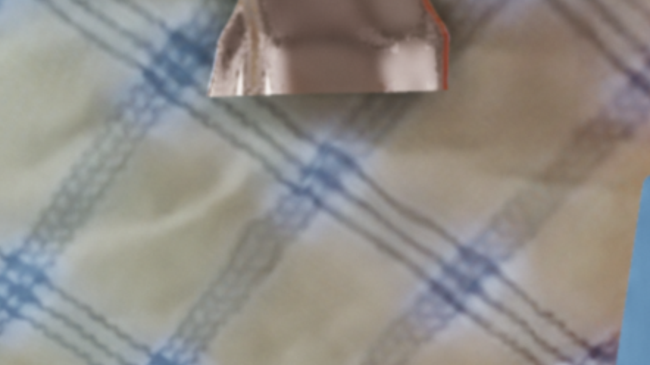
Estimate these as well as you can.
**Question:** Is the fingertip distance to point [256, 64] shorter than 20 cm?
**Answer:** Yes

